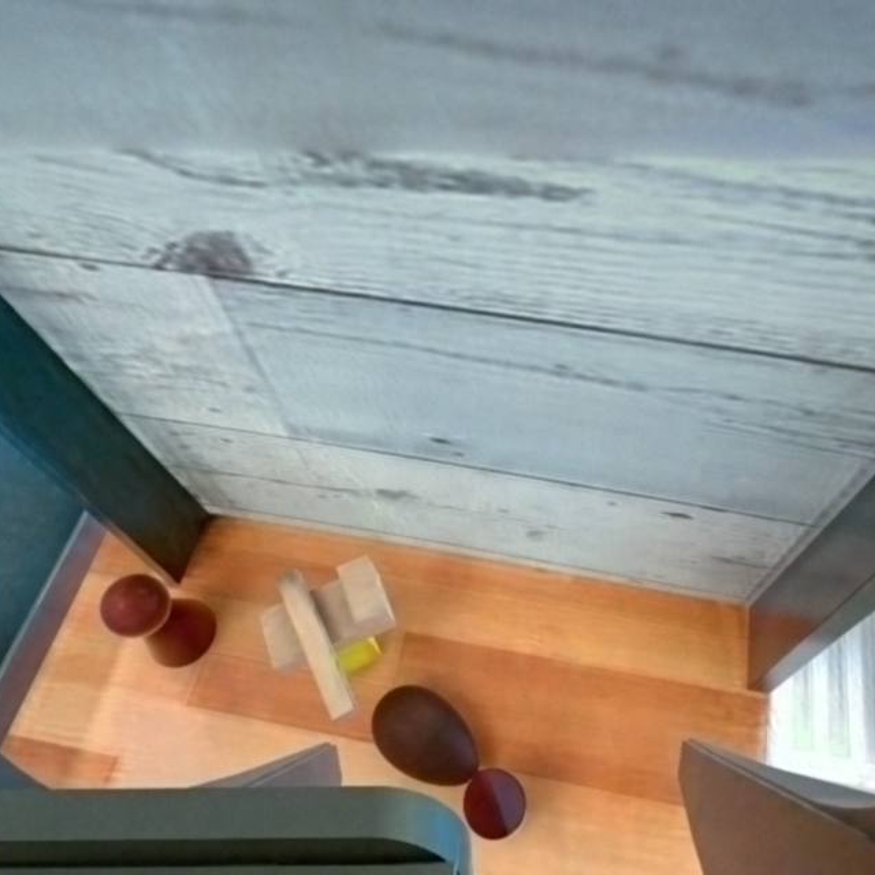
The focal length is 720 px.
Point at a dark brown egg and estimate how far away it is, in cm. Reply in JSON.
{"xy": [446, 754], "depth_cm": 34.1}
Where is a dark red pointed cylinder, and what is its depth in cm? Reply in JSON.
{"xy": [494, 811], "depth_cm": 29.1}
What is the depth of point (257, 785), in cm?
10.8
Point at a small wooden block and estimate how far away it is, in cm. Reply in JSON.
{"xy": [354, 620], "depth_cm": 31.7}
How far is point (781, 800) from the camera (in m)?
0.10
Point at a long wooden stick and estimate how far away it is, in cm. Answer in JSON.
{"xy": [305, 614], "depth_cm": 32.2}
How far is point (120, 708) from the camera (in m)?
0.39
